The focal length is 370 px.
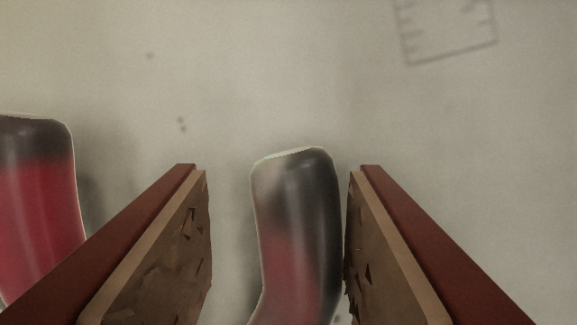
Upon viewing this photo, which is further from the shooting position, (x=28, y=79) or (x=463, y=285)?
(x=28, y=79)

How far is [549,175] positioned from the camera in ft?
0.279

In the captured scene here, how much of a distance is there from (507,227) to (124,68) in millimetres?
99

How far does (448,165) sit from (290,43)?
1.83 inches

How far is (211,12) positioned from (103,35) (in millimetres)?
27

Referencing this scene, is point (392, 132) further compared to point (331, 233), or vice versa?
point (392, 132)

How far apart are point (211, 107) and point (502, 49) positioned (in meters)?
0.068

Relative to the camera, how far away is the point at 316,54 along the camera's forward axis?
85mm

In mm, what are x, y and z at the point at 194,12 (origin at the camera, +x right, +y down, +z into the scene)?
(-22, -35, 86)

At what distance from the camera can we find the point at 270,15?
8.5 centimetres

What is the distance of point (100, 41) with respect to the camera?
88mm

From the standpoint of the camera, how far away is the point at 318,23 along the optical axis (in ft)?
0.277

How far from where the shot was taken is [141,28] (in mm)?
87

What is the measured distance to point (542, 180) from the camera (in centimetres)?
8.5

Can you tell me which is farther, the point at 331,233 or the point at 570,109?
the point at 570,109

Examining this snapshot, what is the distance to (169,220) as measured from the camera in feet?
0.149

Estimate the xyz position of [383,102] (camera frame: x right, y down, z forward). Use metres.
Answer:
(0.022, -0.014, 0.086)

